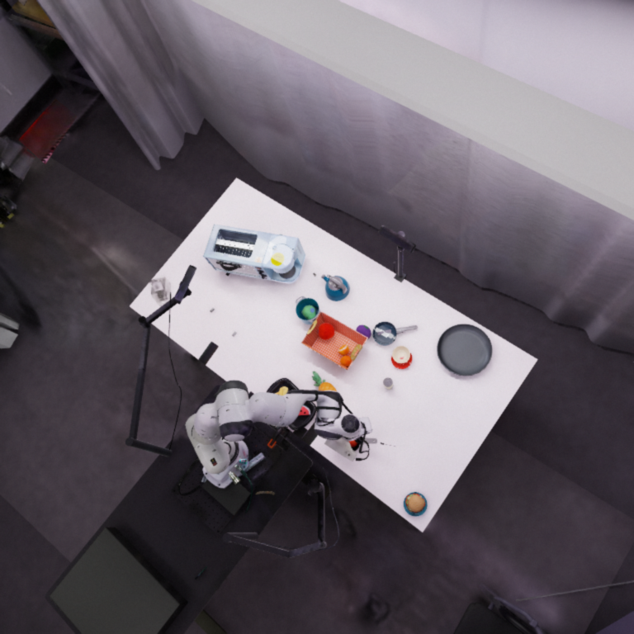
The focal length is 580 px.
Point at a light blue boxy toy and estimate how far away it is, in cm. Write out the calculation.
Pixel: (287, 252)
Opposite edges: (206, 245), (304, 262)
Apparent size = √((304 − 206)² + (262 − 245)²) = 99 px
Actual size ≈ 49.0 cm
Depth = focal length × actual size / apparent size = 580 × 49.0 / 99 = 287.1 cm
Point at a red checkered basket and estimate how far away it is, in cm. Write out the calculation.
Pixel: (357, 339)
Opposite edges: (310, 326), (358, 354)
Apparent size = √((358 − 310)² + (354 − 326)²) = 56 px
Actual size ≈ 26.5 cm
Depth = focal length × actual size / apparent size = 580 × 26.5 / 56 = 274.5 cm
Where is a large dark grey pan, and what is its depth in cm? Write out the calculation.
Pixel: (462, 352)
Opposite edges: (445, 331), (483, 369)
Apparent size = √((483 − 445)² + (369 − 331)²) = 54 px
Actual size ≈ 24.1 cm
Depth = focal length × actual size / apparent size = 580 × 24.1 / 54 = 258.9 cm
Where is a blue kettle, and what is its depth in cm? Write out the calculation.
Pixel: (338, 296)
Opposite edges: (325, 287), (349, 287)
Apparent size = 349 − 325 = 24 px
Actual size ≈ 12.0 cm
Depth = focal length × actual size / apparent size = 580 × 12.0 / 24 = 290.0 cm
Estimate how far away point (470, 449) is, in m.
2.514
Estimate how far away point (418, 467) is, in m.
2.526
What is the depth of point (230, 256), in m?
2.816
